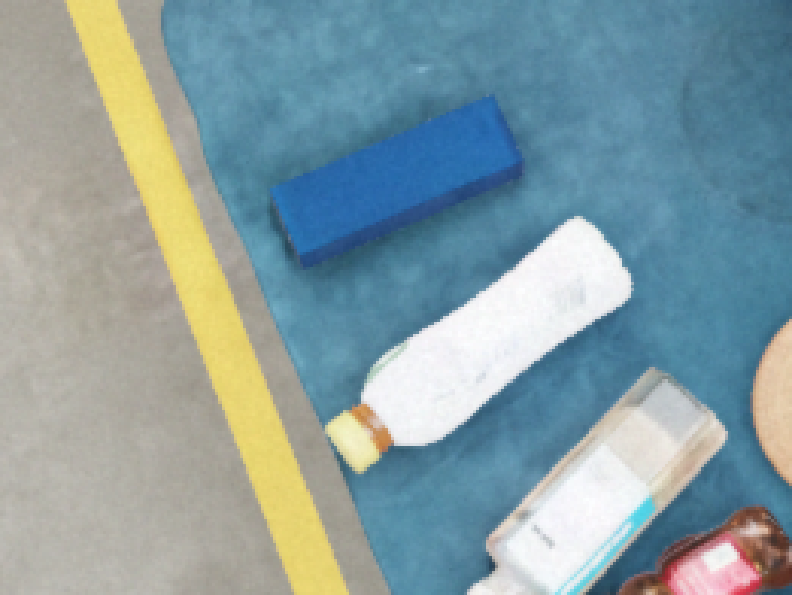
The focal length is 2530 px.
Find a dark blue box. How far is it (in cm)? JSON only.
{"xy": [465, 150], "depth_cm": 170.9}
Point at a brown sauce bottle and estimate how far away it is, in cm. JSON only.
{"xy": [720, 557], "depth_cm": 162.1}
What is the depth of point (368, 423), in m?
1.654
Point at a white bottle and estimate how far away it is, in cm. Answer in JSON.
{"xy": [462, 359], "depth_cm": 164.8}
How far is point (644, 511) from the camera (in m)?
1.637
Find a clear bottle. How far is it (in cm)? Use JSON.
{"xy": [638, 441], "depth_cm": 163.8}
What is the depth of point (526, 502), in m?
1.645
